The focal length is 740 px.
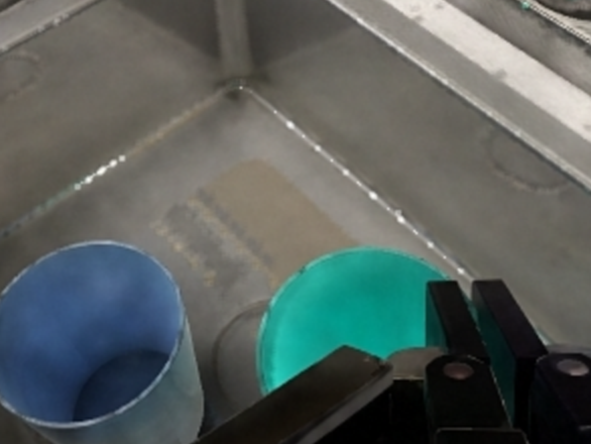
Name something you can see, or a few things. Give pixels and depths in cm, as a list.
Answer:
- blue cup (45, 356): 21.7 cm

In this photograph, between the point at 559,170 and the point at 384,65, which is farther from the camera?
the point at 384,65

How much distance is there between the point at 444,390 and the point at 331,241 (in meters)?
0.157

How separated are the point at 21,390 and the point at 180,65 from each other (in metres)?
0.138

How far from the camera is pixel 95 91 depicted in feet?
0.876

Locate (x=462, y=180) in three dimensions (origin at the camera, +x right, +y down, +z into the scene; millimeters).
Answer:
(54, -14, 238)

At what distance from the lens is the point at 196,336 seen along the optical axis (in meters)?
0.254

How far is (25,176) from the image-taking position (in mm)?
268

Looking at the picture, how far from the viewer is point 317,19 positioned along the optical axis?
9.90 inches

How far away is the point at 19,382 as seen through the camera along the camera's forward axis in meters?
0.200

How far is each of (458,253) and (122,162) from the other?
133 millimetres

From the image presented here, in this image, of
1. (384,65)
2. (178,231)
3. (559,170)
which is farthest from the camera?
(178,231)

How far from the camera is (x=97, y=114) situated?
0.898ft

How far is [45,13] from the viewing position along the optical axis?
0.242 m

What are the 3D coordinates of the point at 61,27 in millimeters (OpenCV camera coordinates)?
(-77, -64, 242)

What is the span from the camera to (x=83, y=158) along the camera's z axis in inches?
11.08

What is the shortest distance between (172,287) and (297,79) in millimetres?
118

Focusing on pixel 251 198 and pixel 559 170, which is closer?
pixel 559 170
